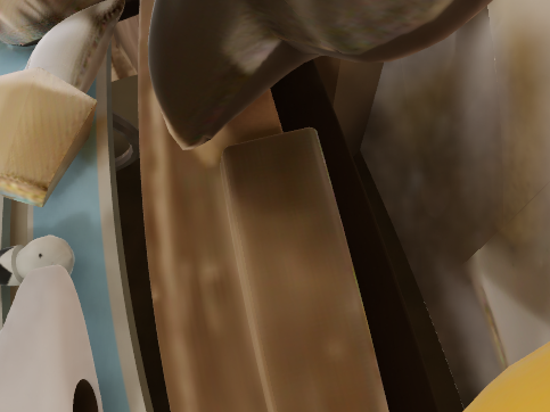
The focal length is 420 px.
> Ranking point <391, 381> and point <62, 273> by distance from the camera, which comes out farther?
point <391, 381>
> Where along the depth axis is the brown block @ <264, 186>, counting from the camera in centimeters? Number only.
9.3
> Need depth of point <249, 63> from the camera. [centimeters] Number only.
8.2
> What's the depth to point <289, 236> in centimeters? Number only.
8.8
